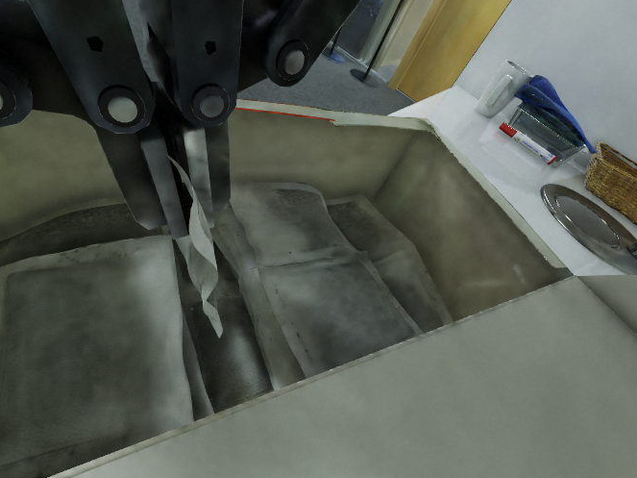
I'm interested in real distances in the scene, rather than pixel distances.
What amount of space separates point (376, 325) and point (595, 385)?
0.273ft

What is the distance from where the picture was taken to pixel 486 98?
77.7cm

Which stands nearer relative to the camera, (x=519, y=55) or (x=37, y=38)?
(x=37, y=38)

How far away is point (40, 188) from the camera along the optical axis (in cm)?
14.4

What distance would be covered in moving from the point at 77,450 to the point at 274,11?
0.13m

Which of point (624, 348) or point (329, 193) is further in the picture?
point (329, 193)

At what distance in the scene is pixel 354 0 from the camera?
0.07 metres

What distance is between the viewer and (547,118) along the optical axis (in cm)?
72.5

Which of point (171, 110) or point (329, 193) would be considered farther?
point (329, 193)

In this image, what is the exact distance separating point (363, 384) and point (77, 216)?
0.14 meters

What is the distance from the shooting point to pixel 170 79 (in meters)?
0.07

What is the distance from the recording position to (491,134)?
2.391 feet

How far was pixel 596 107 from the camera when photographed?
0.78 m

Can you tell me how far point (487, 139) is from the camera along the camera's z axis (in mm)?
691

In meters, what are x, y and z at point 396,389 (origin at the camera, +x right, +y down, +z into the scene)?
(0.021, 0.041, 0.084)

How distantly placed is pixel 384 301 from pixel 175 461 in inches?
5.32

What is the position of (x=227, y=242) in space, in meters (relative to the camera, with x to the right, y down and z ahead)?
(-0.050, 0.004, 0.171)
